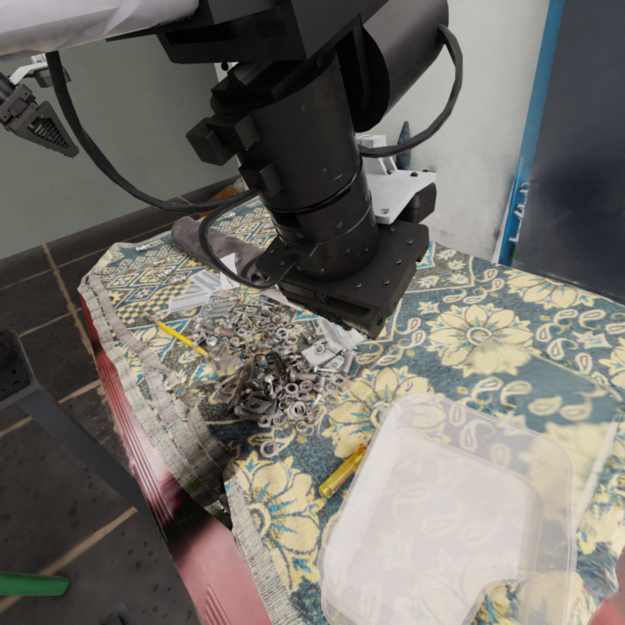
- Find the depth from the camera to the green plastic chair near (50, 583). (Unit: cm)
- About 96.8 cm from the camera.
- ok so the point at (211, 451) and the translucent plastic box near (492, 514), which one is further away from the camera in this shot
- The farther one is the point at (211, 451).
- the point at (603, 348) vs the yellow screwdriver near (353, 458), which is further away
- It's the point at (603, 348).
